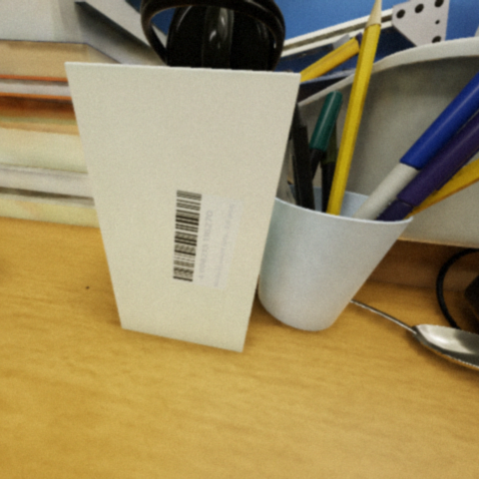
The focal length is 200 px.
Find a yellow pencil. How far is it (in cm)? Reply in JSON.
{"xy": [365, 49], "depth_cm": 10.4}
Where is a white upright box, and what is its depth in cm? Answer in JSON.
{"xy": [178, 163], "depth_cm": 6.9}
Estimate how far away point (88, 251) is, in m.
0.189
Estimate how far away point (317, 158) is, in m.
0.131
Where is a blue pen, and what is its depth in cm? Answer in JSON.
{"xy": [371, 208], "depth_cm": 9.3}
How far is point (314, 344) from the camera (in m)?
0.119
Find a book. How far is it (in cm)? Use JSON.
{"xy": [20, 204], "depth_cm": 22.9}
